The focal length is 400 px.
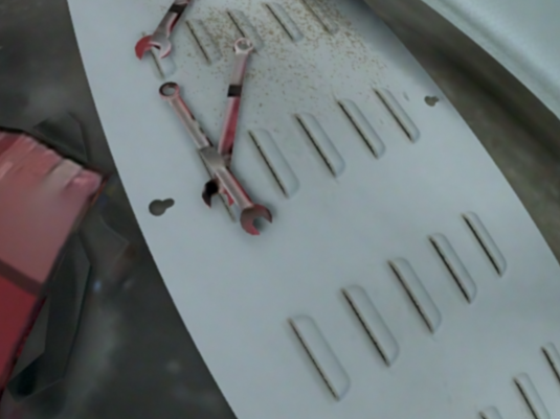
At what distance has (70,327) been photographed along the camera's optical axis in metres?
0.208

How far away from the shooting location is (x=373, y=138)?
29.9cm

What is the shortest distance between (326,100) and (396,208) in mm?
103

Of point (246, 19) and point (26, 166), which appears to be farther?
point (246, 19)

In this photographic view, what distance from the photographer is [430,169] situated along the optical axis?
302 mm

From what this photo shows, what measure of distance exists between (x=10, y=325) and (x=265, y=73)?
0.263 metres

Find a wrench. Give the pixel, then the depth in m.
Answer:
(231, 116), 0.283 m

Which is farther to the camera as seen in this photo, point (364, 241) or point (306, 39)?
point (306, 39)

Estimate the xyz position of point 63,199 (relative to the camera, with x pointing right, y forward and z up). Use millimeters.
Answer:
(-145, 240, 5)

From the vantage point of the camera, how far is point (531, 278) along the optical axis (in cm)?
28.0

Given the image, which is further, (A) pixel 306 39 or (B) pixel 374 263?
(A) pixel 306 39

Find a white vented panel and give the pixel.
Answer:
(153, 155)

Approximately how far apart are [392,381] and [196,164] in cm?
19.3

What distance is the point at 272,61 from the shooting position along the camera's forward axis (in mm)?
317

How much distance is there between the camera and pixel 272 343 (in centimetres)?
23.0

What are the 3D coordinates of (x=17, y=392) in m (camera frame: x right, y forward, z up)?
(-0.157, 0.185, -0.109)

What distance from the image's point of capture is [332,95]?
31.4 centimetres

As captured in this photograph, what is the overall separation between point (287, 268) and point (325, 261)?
1.00 inches

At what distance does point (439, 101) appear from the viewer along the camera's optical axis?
1.103ft
